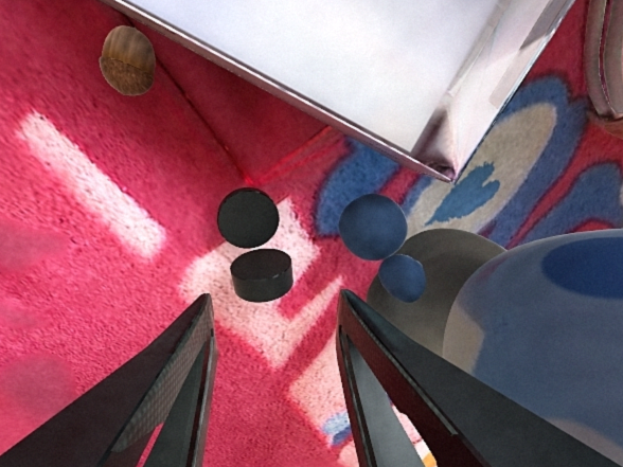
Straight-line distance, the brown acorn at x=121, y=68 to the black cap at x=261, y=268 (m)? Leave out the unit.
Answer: 0.097
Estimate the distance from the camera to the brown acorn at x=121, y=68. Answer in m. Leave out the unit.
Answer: 0.089
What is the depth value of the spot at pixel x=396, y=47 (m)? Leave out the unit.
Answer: 0.132
